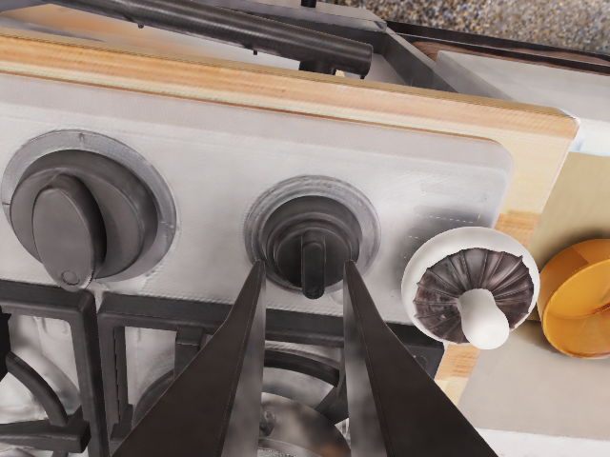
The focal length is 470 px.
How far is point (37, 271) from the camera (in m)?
0.18
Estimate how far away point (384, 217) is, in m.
0.17
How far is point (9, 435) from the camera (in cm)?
19.7
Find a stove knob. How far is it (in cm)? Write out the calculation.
Pixel: (298, 256)
Edges: (280, 278), (342, 203)
Span in pixels = sqrt((342 - 280)^2 + (278 - 203)^2) = 97 px
Physical span: about 3.5 cm
Distance = focal length * physical span / span in pixels = 470 * 3.5 / 97 = 17.0 cm
